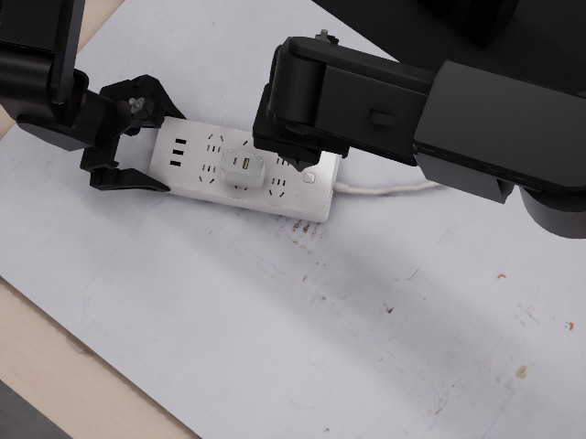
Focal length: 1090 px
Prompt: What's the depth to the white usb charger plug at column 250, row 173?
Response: 1.22 m

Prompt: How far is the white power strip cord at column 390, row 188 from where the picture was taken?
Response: 1.28 m

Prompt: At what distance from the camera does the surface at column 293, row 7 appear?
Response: 1.35 m

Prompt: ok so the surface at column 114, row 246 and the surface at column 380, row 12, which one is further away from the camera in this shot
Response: The surface at column 380, row 12

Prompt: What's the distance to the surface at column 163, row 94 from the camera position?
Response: 1.25 m

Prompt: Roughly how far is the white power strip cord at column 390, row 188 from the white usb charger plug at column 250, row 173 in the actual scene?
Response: 0.17 m

